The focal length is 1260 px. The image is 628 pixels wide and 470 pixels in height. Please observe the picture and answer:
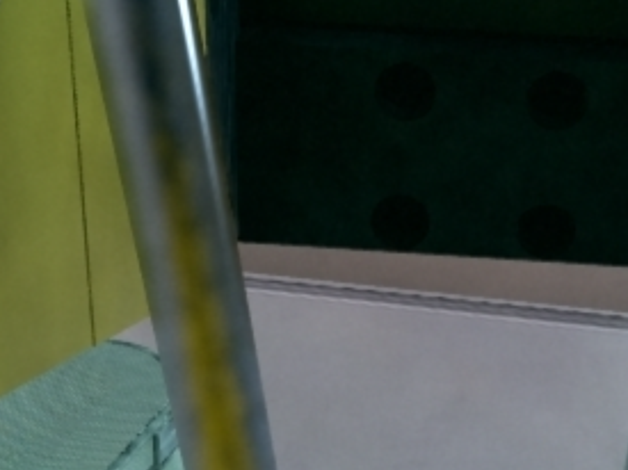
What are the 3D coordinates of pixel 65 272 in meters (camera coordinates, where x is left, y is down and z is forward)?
(0.014, 0.002, 0.076)

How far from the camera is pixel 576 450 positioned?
0.561m

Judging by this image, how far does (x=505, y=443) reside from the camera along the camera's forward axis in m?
0.566

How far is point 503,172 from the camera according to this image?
5.29 inches

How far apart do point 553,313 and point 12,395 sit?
349 mm

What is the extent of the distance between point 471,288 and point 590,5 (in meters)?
0.642

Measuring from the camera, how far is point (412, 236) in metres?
0.142

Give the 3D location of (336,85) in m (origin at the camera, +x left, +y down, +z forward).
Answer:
(-0.003, -0.016, 0.133)

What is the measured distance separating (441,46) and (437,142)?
10mm

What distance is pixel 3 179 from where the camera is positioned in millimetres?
64

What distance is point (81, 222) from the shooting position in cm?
7.9

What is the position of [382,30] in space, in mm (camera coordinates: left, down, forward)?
(-8, -22, 136)

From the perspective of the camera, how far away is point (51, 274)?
0.073 metres

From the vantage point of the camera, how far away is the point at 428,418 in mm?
585

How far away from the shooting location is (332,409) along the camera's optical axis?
1.941 ft
